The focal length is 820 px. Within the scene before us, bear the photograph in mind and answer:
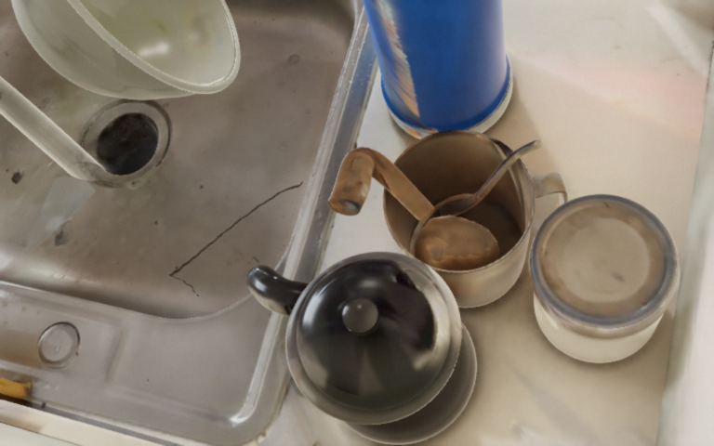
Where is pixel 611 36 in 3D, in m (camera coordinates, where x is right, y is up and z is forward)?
(0.229, 0.168, 0.738)

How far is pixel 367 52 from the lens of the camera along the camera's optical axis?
778mm

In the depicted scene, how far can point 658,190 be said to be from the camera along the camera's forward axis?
67.7cm

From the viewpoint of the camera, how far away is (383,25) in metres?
0.594

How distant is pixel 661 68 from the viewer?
2.352ft

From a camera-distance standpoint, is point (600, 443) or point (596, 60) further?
point (596, 60)

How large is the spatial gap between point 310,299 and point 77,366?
285 mm

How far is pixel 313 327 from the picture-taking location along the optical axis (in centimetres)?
53.5

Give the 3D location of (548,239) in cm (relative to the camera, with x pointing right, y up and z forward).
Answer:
(13.2, -1.1, 56.4)

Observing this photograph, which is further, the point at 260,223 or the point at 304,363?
the point at 260,223

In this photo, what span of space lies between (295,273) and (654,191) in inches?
12.17

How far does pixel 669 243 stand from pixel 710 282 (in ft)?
0.189

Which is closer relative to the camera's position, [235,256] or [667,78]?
[667,78]

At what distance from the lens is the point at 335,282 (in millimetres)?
545

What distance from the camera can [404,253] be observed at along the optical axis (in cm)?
59.8

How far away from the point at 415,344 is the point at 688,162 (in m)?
0.318

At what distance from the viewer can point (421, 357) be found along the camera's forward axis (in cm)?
51.4
